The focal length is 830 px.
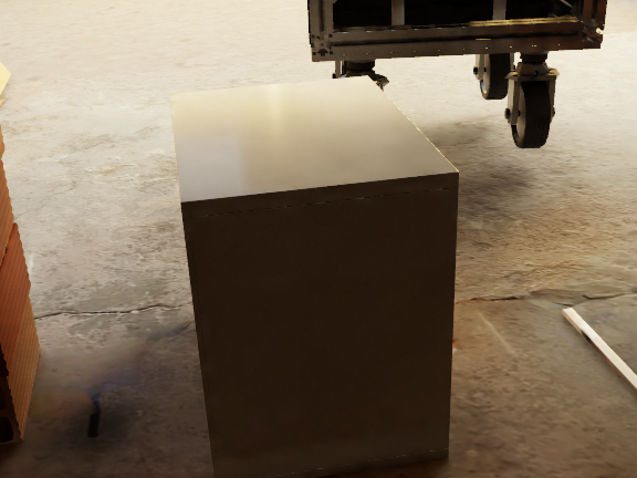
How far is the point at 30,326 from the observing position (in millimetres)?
1045

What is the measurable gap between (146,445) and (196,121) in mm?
357

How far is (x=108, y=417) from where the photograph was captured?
0.955 metres

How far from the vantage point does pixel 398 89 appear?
7.238 feet

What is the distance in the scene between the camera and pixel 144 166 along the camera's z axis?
1.744m

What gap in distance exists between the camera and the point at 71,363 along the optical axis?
105.9 centimetres

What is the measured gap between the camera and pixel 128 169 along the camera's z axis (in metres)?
1.727

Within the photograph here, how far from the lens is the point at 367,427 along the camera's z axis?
0.840 m

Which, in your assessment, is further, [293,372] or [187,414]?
[187,414]

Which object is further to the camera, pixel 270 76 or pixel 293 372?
pixel 270 76

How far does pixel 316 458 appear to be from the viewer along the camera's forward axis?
2.772 ft

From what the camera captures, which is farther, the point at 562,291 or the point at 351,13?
the point at 351,13

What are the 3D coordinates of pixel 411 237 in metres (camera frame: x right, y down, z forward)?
(0.085, -0.002, 0.755)

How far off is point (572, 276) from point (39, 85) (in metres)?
1.706

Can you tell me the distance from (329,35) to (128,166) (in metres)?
0.541

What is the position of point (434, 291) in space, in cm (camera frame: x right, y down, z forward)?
(10.9, 4.9, 78.5)

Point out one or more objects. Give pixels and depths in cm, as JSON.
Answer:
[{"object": "rectangular box", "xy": [355, 365], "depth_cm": 80.4}]

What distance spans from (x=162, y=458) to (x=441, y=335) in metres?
0.329
